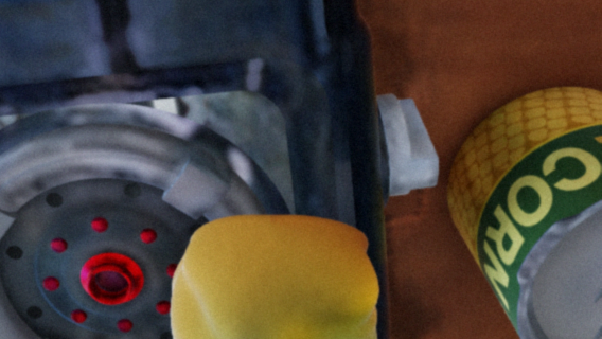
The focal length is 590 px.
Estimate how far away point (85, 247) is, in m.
0.144
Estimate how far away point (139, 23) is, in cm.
12.6
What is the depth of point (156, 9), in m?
0.125
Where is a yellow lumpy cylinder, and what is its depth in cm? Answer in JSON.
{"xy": [232, 319], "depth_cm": 8.1}
